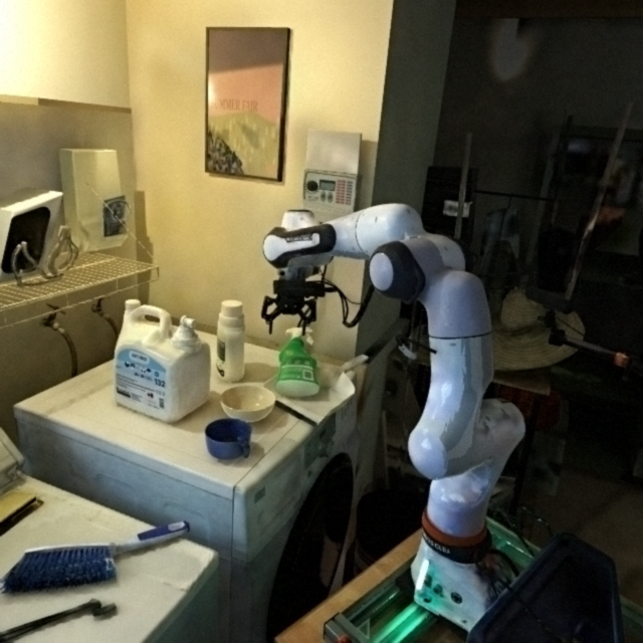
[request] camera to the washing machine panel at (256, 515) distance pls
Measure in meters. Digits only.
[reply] 1.14
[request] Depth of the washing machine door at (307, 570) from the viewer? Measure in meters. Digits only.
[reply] 1.41
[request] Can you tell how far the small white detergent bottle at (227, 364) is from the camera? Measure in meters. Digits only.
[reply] 1.52
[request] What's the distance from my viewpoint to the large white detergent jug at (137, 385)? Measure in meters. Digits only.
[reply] 1.31
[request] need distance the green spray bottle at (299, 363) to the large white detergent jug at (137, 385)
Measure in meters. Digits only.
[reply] 0.44
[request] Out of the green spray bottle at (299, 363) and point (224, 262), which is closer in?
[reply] green spray bottle at (299, 363)
